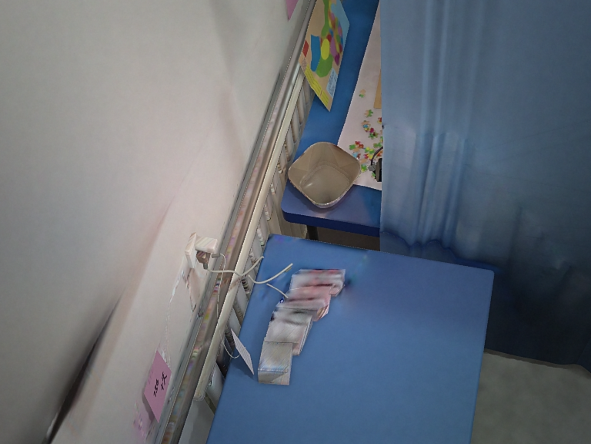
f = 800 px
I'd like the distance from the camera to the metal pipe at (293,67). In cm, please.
251 cm

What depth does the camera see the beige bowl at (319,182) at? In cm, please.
255 cm

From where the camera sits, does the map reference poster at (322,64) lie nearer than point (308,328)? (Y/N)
N

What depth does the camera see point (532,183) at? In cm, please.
198 cm

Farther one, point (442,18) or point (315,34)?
point (315,34)

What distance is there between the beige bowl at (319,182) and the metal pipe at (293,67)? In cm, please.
37 cm

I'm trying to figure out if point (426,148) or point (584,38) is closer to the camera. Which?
point (584,38)

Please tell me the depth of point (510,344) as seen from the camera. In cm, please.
282 cm

